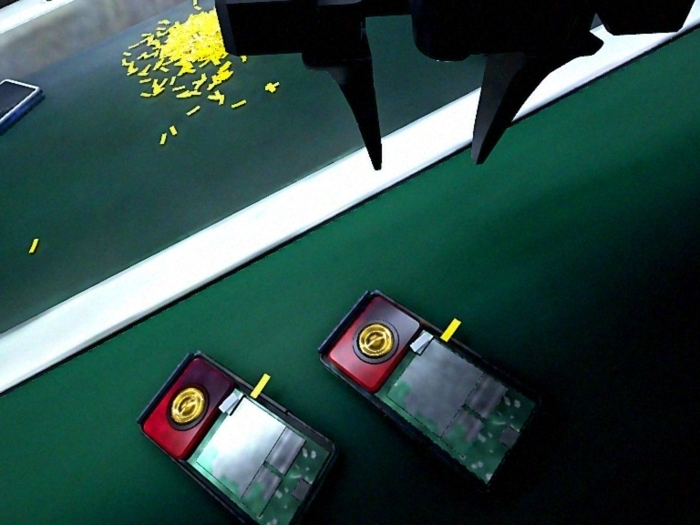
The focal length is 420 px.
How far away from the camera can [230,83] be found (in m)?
0.428

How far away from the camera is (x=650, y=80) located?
1.025 ft

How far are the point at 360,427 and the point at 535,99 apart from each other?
0.272m

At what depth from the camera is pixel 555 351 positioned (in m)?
0.225

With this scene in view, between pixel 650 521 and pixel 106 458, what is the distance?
0.927 ft

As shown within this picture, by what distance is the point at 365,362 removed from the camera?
0.744 ft

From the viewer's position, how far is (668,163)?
27.2cm

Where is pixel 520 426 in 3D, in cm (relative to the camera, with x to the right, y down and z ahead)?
(8.2, 7.9, 20.1)

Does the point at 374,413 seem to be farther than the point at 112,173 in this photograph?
No

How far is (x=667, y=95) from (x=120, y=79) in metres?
0.533

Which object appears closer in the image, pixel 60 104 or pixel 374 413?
pixel 374 413

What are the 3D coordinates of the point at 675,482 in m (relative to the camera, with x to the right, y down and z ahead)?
(0.144, 0.098, 0.185)

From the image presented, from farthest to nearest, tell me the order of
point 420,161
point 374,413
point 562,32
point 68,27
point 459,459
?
point 68,27 → point 420,161 → point 374,413 → point 459,459 → point 562,32

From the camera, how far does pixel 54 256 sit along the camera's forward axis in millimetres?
346

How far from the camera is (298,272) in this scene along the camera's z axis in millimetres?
290

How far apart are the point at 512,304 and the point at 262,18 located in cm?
19.4

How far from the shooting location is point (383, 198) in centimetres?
30.8

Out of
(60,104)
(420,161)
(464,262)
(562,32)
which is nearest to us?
(562,32)

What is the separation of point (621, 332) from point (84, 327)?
343 millimetres

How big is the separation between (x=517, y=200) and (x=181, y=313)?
0.243 meters

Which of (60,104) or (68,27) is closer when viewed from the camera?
(60,104)

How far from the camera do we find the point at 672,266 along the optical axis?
0.774 ft

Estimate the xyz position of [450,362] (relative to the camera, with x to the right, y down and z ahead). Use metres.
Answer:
(0.054, 0.053, 0.222)
